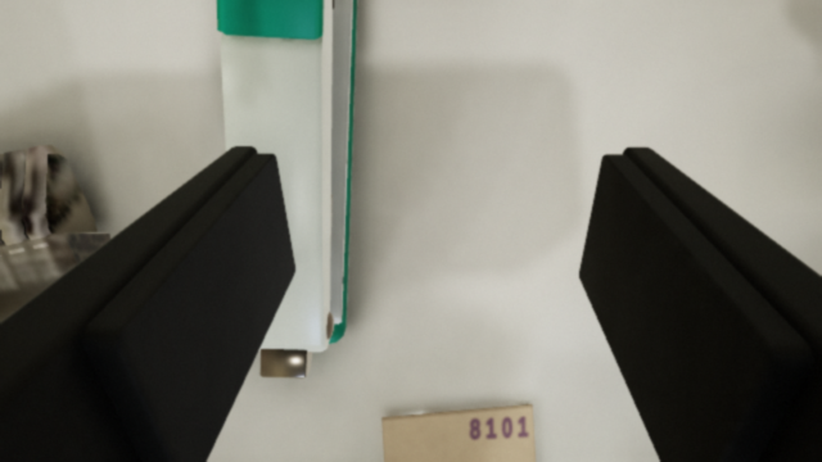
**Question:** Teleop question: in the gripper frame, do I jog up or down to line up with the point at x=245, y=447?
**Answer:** Move down.

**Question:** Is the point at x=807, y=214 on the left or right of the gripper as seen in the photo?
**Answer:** I'm going with right.

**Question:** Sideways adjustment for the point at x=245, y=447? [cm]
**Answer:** 5.3 centimeters left, more or less.

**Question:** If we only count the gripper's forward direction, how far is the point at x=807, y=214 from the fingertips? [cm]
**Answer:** 7.0 centimeters more.

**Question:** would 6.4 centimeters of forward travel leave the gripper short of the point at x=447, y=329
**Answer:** No

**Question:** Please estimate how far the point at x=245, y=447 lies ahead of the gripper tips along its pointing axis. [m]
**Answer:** Approximately 0.015 meters.

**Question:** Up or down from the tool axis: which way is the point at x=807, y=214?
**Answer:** It's down.

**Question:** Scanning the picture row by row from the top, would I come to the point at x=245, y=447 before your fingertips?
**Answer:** No.

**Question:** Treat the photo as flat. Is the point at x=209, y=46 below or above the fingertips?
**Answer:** The point at x=209, y=46 appears above the fingertips in the photo.

